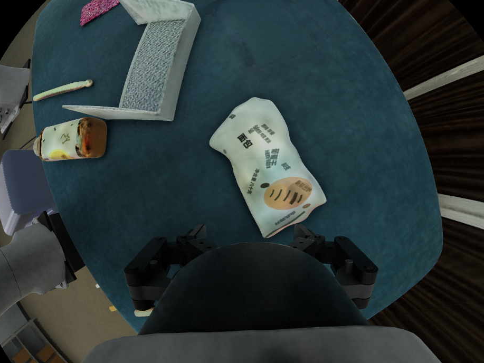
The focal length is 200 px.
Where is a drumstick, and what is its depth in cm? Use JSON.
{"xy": [79, 86], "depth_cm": 22.1}
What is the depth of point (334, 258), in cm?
13.3
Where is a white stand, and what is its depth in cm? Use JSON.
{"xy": [162, 32], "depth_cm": 21.9}
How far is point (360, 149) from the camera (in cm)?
25.6
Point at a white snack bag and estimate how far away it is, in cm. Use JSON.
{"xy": [254, 160], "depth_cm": 23.2}
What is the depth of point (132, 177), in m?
0.26
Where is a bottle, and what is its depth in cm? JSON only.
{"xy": [80, 142], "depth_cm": 19.4}
